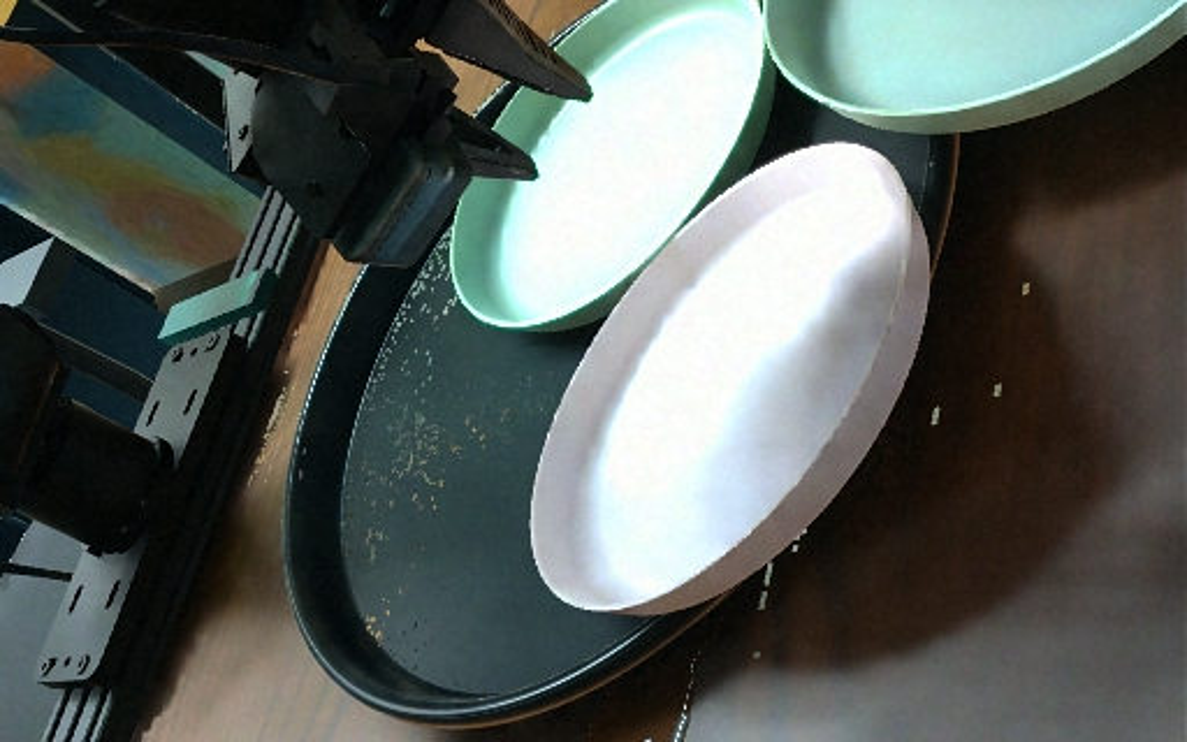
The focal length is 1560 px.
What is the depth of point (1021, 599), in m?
0.445
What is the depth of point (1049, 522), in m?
0.451
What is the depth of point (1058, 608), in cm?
43.5
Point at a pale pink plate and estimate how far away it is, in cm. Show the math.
Pixel: (773, 355)
Endpoints: (573, 604), (896, 173)
Size in the image = √((896 - 573)² + (604 - 173)²) = 539 px
Real size ≈ 18.3 cm
Distance from the camera = focal length × real size / size in the image = 1560 × 18.3 / 539 = 53.0 cm
